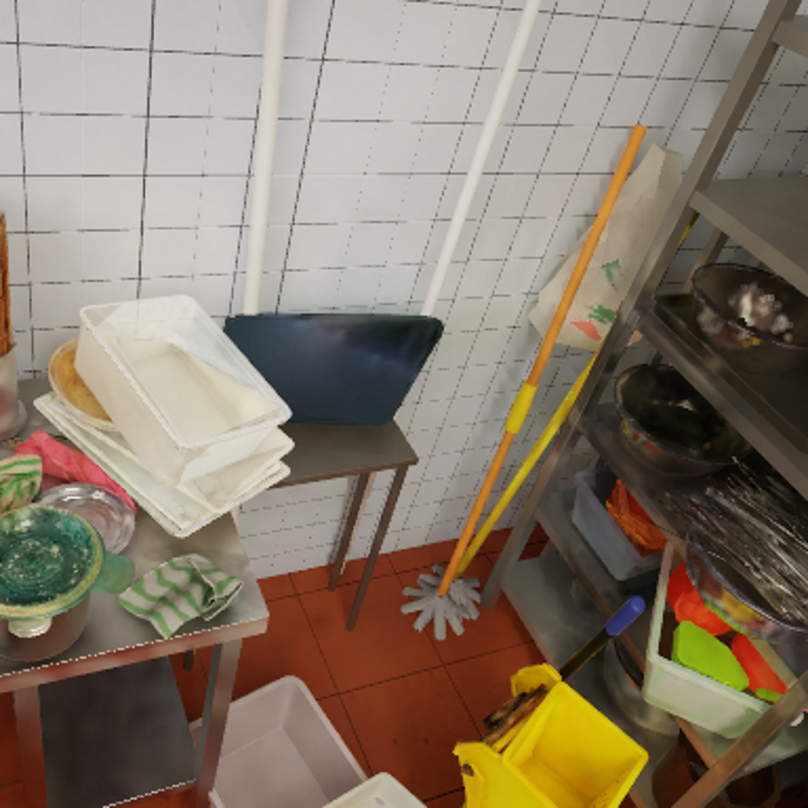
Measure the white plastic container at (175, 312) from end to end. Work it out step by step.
Physical size: about 34.1 cm
Edges: (117, 301), (235, 462)
Size in pixels = sqrt((235 - 117)^2 + (462 - 301)^2) = 200 px
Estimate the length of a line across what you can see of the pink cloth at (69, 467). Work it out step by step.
Physical size: about 21.1 cm
Edges: (26, 442), (134, 504)
Size in pixels = sqrt((134 - 26)^2 + (504 - 442)^2) = 125 px
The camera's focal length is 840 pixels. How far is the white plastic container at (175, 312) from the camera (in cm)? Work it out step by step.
Distance from the camera = focal length * physical size / size in pixels = 840 * 34.1 / 200 = 143.2 cm
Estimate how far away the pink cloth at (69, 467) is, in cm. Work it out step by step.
Distance from the camera = focal length * physical size / size in pixels = 840 * 21.1 / 125 = 141.8 cm
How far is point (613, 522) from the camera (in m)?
1.881
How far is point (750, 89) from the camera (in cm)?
142.0
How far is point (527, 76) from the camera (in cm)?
152.7
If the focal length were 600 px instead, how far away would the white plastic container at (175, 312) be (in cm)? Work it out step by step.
Distance from the camera = focal length * physical size / size in pixels = 600 * 34.1 / 200 = 102.3 cm
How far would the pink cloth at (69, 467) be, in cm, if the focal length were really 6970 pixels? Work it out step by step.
Distance from the camera = focal length * physical size / size in pixels = 6970 * 21.1 / 125 = 1176.5 cm
